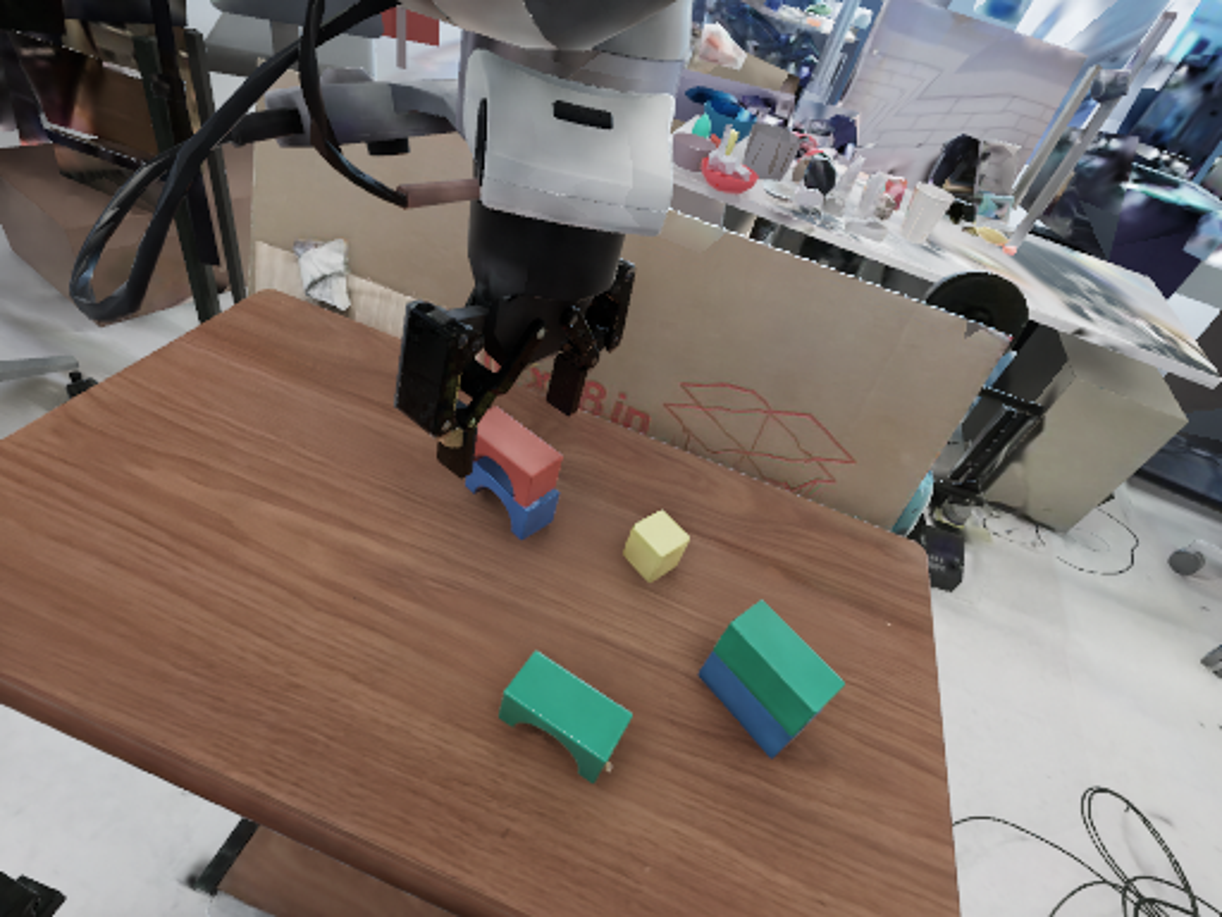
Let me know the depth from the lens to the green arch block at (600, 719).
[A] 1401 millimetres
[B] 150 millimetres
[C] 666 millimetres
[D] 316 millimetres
[D] 316 millimetres
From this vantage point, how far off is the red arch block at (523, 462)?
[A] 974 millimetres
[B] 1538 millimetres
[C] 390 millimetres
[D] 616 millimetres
[C] 390 millimetres
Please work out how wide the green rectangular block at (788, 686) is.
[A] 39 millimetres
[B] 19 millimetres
[A] 39 millimetres
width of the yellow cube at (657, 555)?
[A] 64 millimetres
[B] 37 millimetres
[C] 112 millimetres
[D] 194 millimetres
[B] 37 millimetres
